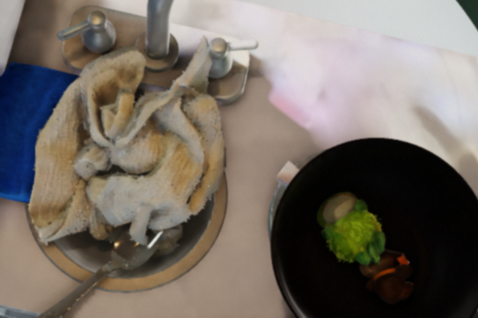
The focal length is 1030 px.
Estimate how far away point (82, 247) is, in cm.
88.0
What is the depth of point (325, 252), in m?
0.834
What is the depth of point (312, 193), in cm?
82.9
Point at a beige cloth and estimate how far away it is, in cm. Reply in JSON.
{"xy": [61, 203], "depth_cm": 83.3}
